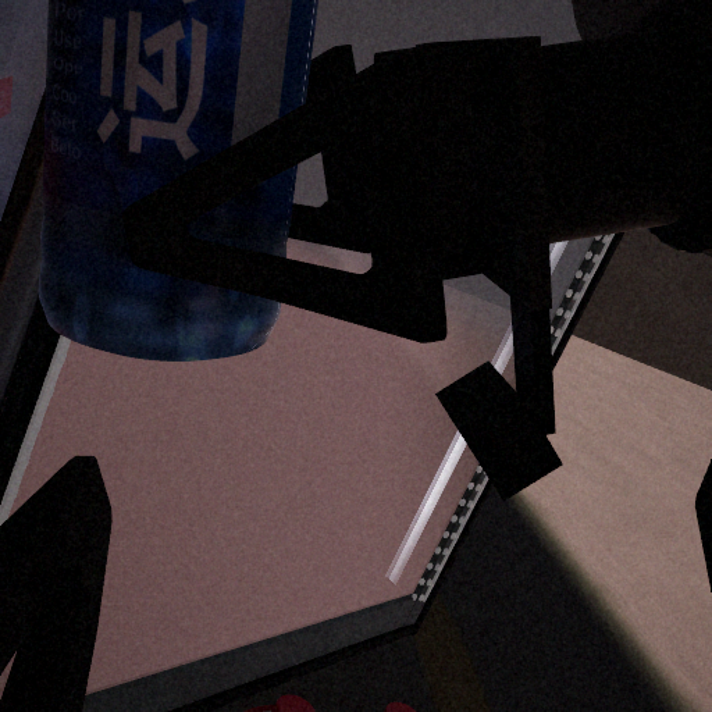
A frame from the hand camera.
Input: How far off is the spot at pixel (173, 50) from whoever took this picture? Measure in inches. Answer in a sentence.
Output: In camera coordinates, the spot at pixel (173, 50) has a depth of 7.7 inches.
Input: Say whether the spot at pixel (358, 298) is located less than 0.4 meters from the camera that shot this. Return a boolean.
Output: true
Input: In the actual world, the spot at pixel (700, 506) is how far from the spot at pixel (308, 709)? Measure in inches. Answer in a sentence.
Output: The spot at pixel (700, 506) and the spot at pixel (308, 709) sit about 38.4 inches from each other.
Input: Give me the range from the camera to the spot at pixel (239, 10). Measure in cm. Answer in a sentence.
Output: The spot at pixel (239, 10) sits 19.7 centimeters from the camera.
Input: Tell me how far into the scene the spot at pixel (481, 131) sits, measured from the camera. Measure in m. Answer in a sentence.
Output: The spot at pixel (481, 131) is at a depth of 0.228 meters.
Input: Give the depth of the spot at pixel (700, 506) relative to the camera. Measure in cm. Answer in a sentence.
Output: The spot at pixel (700, 506) lies at roughly 12.5 centimeters from the camera.
